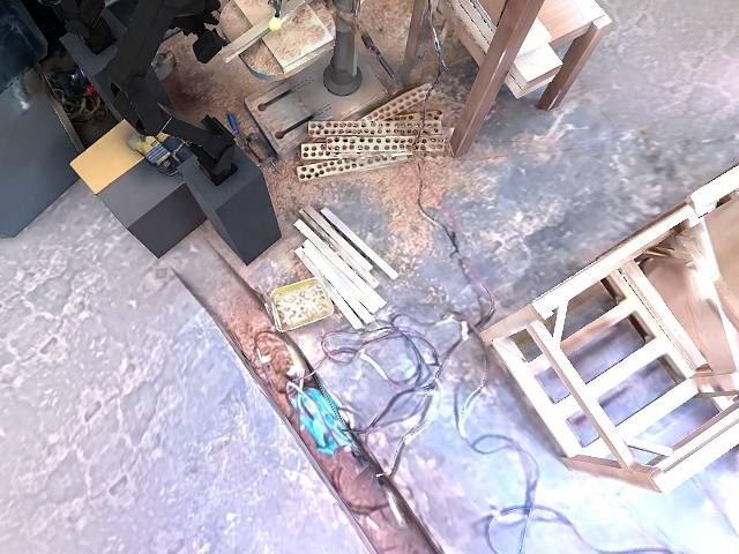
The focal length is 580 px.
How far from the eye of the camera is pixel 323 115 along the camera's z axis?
1.820 m

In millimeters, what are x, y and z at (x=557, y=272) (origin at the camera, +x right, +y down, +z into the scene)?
(565, -12, 1793)

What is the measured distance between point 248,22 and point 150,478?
123.5 centimetres

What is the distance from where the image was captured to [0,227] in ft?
5.412

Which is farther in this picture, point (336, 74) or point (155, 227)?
point (336, 74)

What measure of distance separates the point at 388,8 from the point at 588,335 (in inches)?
49.26

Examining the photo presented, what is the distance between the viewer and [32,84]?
140.0 cm

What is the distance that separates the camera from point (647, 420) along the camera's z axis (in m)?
1.617

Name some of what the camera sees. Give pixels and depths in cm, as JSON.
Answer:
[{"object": "wooden furniture", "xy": [512, 13], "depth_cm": 123.1}, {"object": "wooden board", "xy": [291, 38], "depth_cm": 140.9}, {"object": "perforated strip", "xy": [377, 124], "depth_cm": 179.2}]

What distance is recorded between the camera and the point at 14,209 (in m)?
1.644

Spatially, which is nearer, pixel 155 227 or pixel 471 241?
pixel 155 227

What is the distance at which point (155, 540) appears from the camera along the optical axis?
1546 mm

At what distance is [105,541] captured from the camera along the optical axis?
1.536 metres

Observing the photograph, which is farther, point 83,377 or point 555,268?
point 555,268

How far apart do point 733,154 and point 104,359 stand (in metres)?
2.044

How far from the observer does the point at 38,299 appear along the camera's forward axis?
1.684m

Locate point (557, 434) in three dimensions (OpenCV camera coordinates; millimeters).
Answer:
(504, 425, 1599)

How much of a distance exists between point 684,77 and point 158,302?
1.840 metres
